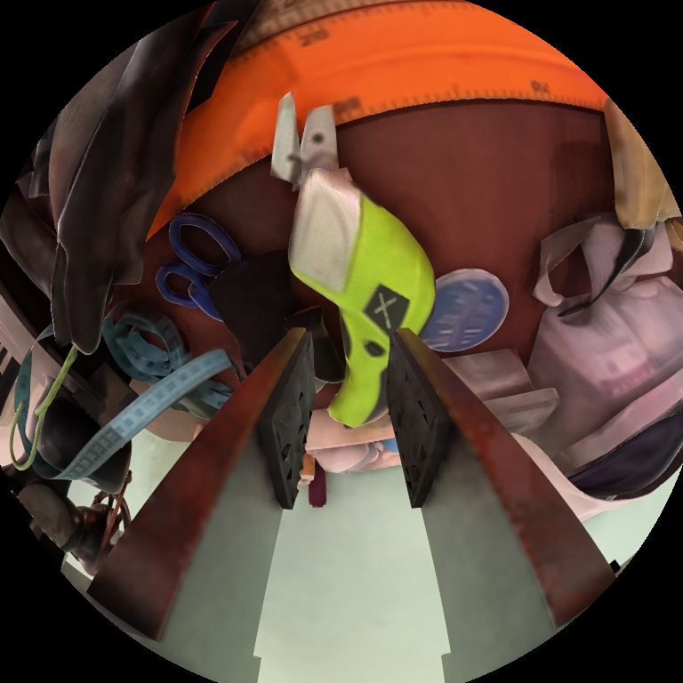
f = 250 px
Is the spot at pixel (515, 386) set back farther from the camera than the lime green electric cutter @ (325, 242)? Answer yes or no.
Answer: Yes
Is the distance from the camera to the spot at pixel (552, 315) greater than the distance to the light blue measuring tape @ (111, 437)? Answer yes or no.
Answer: Yes
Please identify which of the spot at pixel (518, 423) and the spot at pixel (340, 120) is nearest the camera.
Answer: spot at pixel (340, 120)
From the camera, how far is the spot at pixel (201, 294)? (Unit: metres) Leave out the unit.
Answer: 0.139
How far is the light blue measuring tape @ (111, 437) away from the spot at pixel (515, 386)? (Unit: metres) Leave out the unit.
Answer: 0.296
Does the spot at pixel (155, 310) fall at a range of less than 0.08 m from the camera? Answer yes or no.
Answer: No
